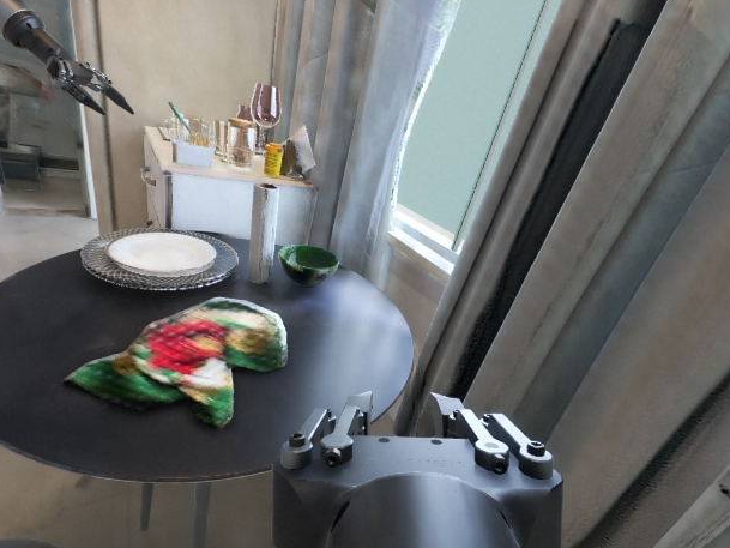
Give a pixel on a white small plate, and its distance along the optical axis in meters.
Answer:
[134,246], 0.726 meters

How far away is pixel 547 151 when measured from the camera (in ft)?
1.472

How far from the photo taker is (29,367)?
0.439m

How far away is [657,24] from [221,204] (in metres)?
0.864

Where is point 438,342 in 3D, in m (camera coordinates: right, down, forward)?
(0.131, 0.127, 0.623)

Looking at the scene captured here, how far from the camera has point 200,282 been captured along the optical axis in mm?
680

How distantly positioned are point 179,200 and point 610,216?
868 millimetres

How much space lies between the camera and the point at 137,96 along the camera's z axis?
1213 millimetres

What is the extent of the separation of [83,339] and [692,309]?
0.729 metres

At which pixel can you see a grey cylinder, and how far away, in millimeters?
(258, 235), 719 millimeters

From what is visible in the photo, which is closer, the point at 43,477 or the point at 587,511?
the point at 587,511

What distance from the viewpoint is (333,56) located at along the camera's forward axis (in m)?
0.920

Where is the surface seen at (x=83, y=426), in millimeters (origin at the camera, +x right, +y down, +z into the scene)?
(-313, 171, 383)

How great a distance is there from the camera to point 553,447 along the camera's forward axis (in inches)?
17.59

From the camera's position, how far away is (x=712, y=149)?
37.3cm

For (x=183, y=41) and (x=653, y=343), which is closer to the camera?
(x=653, y=343)

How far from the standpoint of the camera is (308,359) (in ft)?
1.874

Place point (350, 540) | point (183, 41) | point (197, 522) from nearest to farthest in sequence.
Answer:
point (350, 540)
point (197, 522)
point (183, 41)

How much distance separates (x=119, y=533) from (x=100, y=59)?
1.376 metres

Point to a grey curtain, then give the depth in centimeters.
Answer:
(378, 155), 86.8 centimeters
